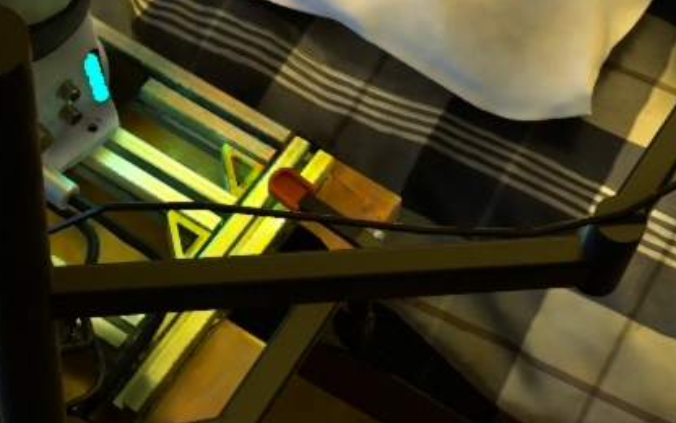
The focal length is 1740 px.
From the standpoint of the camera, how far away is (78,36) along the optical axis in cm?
131.1

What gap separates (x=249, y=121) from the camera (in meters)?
1.405

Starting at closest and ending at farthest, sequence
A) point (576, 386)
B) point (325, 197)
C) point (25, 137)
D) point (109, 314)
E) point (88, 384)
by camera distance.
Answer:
point (25, 137) → point (109, 314) → point (88, 384) → point (325, 197) → point (576, 386)

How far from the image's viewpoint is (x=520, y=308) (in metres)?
1.526

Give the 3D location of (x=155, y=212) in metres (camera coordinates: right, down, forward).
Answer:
(-0.145, 0.001, 1.380)

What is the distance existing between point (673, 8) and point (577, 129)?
0.181 metres

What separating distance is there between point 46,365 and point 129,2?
0.808m

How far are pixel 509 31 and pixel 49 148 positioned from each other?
17.12 inches

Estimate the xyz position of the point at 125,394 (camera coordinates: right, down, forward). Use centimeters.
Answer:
(-15.8, 13.6, 128.5)

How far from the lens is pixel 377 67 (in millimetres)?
1596

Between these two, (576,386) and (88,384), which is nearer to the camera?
(88,384)

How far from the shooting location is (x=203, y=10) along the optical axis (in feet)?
5.294

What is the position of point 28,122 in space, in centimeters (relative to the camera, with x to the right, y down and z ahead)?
(-12.0, -3.4, 67.5)

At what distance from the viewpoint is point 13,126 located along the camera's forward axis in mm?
667

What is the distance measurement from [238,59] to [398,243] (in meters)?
0.224

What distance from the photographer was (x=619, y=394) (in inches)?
59.15

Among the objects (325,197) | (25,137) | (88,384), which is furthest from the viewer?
(325,197)

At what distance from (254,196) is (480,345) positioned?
28.9 cm

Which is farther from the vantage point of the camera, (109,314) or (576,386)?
(576,386)

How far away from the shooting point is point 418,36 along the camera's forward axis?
61.38 inches

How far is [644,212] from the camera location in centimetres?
82.6

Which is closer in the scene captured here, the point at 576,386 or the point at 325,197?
the point at 325,197

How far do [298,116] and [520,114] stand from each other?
0.199 metres
